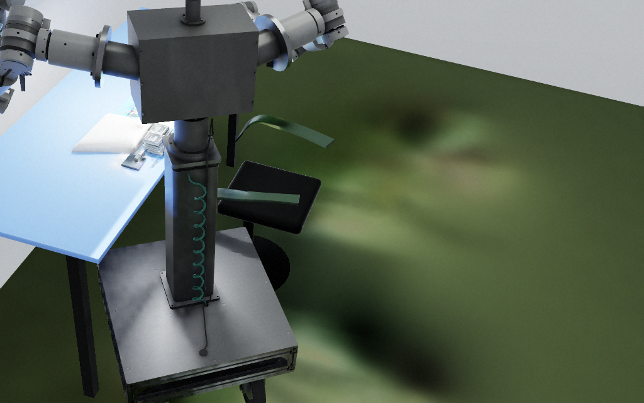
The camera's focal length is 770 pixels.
Checking: how far is the surface at (x=216, y=22) from my camera right now? It's about 2.07 meters away.
Range to the office chair at (x=279, y=208)? 3.07 meters or so.
what depth is the surface at (x=241, y=71) at Maybe 2.12 meters.
Estimate the camera's range to the surface at (x=283, y=357). The camera is 2.60 meters from the surface at (x=283, y=357).
Which would the camera see as farther away: the surface at (x=20, y=10) or the surface at (x=175, y=386)? My answer is the surface at (x=175, y=386).
If I'm looking through this camera, how far away is the surface at (x=156, y=386)? It's 2.54 meters away.
If I'm looking through this camera, how far away is the surface at (x=165, y=289)? Around 2.68 meters.
What's the length of the vector from the office chair at (x=279, y=208) to the surface at (x=283, y=357)? They're about 0.69 meters apart.
